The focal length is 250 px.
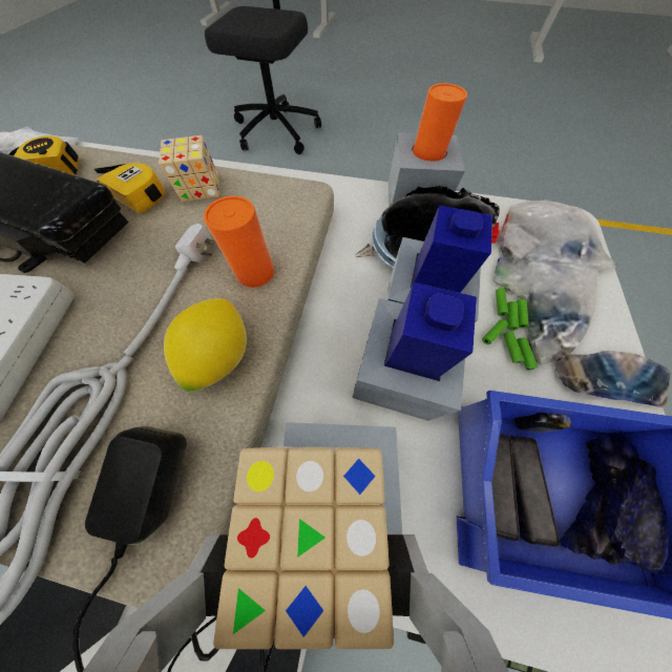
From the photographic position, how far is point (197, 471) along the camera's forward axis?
221mm

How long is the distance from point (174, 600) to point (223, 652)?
990 millimetres

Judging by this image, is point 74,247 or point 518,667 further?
point 74,247

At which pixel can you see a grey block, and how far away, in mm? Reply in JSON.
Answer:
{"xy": [438, 396], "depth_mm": 216}

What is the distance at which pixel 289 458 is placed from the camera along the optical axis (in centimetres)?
9.8

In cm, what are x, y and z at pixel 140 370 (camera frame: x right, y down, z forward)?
(-20.6, 3.6, 26.1)

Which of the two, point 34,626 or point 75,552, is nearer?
point 75,552

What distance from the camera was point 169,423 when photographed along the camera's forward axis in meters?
0.238

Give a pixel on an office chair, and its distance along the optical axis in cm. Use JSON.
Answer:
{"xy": [273, 44], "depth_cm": 126.1}

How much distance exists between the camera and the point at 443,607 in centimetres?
7.6

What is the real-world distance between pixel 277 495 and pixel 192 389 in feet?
0.541

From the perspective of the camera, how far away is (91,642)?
610 millimetres

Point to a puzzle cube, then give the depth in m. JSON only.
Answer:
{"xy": [292, 557], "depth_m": 0.085}

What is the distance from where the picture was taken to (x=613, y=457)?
9.44 inches

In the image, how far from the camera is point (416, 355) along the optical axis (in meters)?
0.194

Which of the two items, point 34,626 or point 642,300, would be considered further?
point 642,300

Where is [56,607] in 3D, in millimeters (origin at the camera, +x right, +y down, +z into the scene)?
(-585, 568, 518)

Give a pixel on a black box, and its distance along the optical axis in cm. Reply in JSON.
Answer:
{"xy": [82, 211], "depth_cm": 28.1}

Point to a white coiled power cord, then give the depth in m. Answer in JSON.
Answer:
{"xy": [36, 534], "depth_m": 0.191}

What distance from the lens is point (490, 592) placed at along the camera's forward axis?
8.74 inches

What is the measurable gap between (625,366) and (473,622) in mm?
385

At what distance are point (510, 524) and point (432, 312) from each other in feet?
0.721
